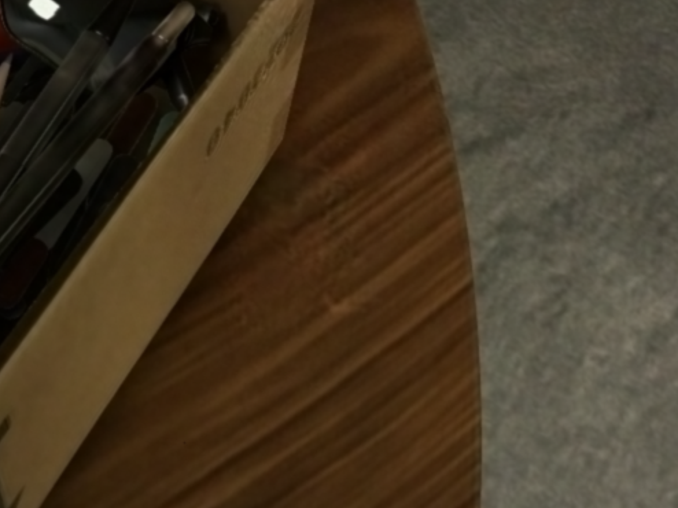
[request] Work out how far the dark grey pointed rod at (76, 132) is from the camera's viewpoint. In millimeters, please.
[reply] 327
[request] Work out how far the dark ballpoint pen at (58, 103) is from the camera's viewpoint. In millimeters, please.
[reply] 328
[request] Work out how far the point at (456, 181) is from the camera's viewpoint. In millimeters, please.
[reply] 420
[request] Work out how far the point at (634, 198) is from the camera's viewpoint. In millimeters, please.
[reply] 1022
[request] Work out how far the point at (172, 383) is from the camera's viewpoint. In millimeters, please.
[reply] 372
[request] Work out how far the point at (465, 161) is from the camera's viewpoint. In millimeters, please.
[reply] 1002
